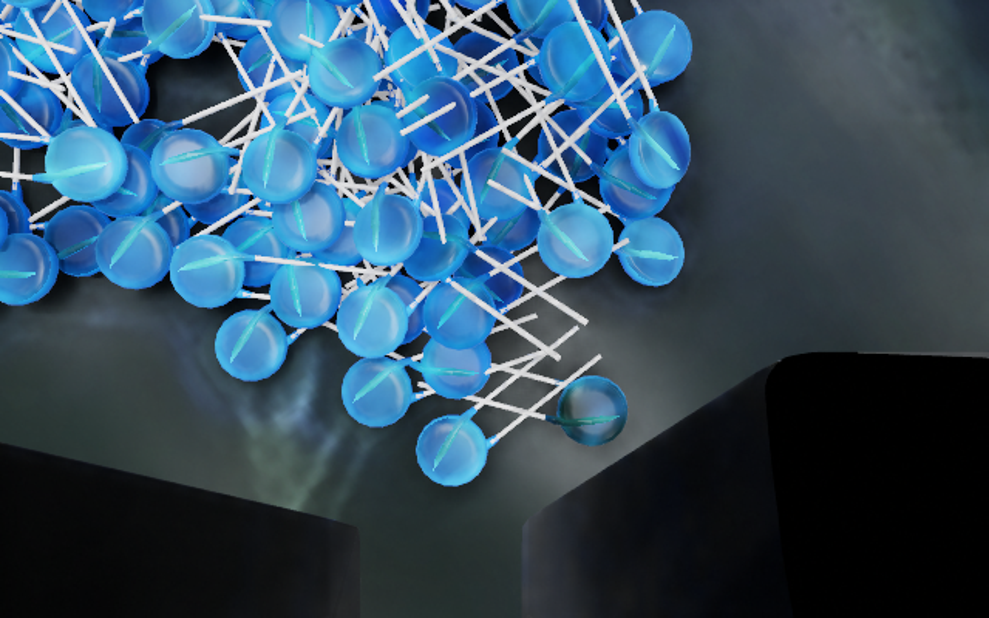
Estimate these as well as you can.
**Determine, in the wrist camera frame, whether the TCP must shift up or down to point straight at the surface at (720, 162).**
up

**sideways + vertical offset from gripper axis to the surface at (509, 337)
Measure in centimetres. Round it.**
right by 1 centimetre and up by 3 centimetres

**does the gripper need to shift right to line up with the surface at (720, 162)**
yes

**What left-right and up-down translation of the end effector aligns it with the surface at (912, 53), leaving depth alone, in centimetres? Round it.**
right by 9 centimetres and up by 8 centimetres

